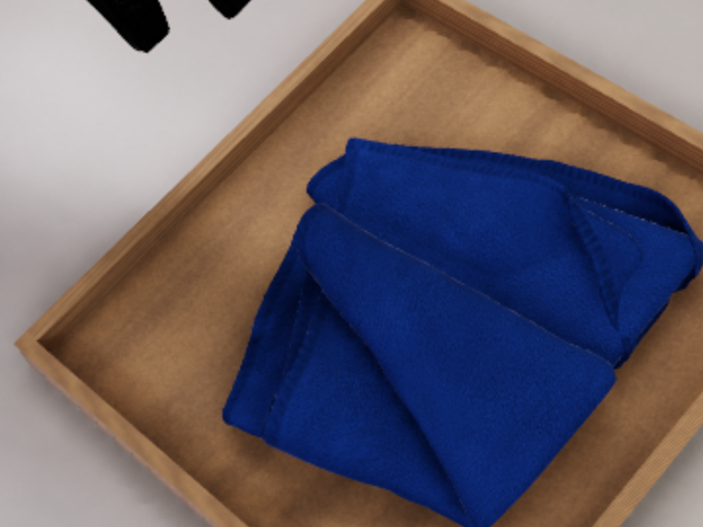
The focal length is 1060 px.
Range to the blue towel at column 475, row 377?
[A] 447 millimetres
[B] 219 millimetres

[A] 447 millimetres

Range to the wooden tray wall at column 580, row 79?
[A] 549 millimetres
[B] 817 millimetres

[A] 549 millimetres

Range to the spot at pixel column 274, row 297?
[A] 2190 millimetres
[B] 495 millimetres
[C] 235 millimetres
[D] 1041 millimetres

[B] 495 millimetres

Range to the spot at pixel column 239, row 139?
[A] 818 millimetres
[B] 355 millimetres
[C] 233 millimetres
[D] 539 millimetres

[D] 539 millimetres

